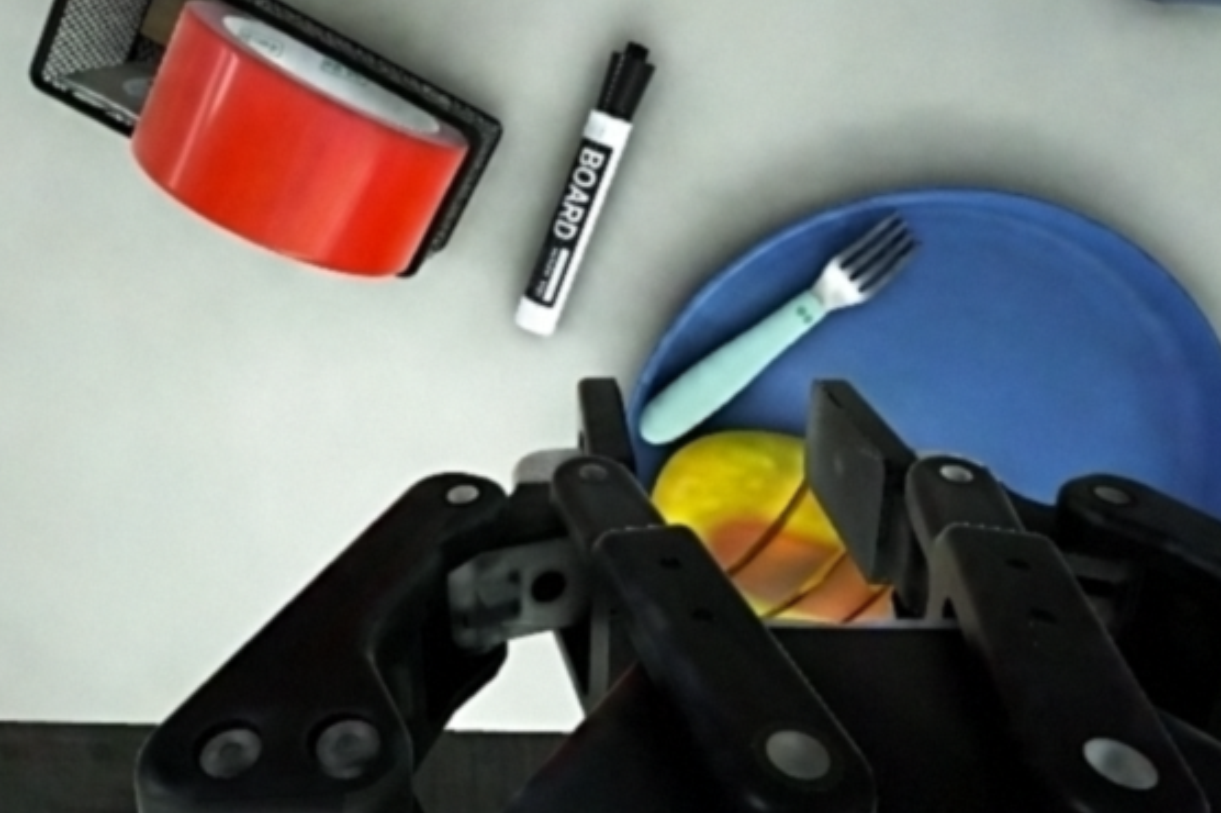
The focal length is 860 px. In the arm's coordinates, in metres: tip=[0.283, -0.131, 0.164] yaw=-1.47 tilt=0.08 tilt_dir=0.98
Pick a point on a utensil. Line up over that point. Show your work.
Utensil: pixel (758, 348)
Where the gripper would land: (652, 244)
Gap right in the image ≈ 0.043 m
Gap up in the image ≈ -0.039 m
Image right, in the arm's axes = (cos(yaw), sin(yaw)) = (cos(-1.47), sin(-1.47)) = (0.101, -0.995)
Image up, in the arm's axes = (-sin(yaw), cos(yaw)) = (0.995, 0.101)
Move = gap right · image right + gap up · image up = 0.043 · (0.101, -0.995) + (-0.039) · (0.995, 0.101) = (-0.034, -0.047) m
Target = tip + move = (0.283, -0.131) + (-0.034, -0.047) = (0.249, -0.178) m
Length of the move = √((-0.034)² + (-0.047)²) = 0.058 m
Lined up before the move (within 0.02 m)? 0.058 ≥ 0.02, so no
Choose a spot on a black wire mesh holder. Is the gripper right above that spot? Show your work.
Black wire mesh holder: pixel (293, 31)
Where the gripper would land: (652, 244)
Gap right in the image ≈ -0.124 m
Gap up in the image ≈ 0.081 m
Image right, in the arm's axes = (cos(yaw), sin(yaw)) = (cos(-1.47), sin(-1.47)) = (0.101, -0.995)
Image up, in the arm's axes = (-sin(yaw), cos(yaw)) = (0.995, 0.101)
Move = gap right · image right + gap up · image up = -0.124 · (0.101, -0.995) + 0.081 · (0.995, 0.101) = (0.068, 0.132) m
Target = tip + move = (0.283, -0.131) + (0.068, 0.132) = (0.351, 0.001) m
Length of the move = √(0.068² + 0.132²) = 0.148 m
Lined up (within 0.02 m)? 0.148 ≥ 0.02, so no
